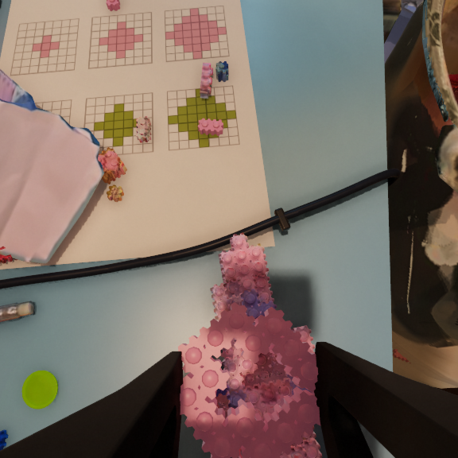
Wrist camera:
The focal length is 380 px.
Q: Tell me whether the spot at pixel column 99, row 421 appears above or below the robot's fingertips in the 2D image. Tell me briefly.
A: The spot at pixel column 99, row 421 appears below the robot's fingertips in the 2D image.
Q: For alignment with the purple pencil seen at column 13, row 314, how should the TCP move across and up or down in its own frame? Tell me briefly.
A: The gripper should go 124mm left and 38mm down.
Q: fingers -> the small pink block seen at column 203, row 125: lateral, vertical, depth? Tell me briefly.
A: 20mm left, 63mm up and 163mm forward, relative to the hand.
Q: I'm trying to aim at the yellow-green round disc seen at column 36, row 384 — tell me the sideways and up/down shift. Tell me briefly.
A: 108mm left and 72mm down, then it's aligned.
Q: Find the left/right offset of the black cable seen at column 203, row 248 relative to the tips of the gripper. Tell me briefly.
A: I'd say 18mm left.
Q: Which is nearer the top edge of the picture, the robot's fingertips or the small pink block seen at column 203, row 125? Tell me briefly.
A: The small pink block seen at column 203, row 125 is closer to the top edge than the robot's fingertips.
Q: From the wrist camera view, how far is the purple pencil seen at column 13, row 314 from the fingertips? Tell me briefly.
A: 164mm.
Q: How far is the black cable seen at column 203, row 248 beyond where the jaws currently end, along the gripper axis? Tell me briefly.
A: The black cable seen at column 203, row 248 is 116mm ahead.
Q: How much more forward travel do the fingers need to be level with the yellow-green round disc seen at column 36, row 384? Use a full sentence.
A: The yellow-green round disc seen at column 36, row 384 is 85mm ahead.
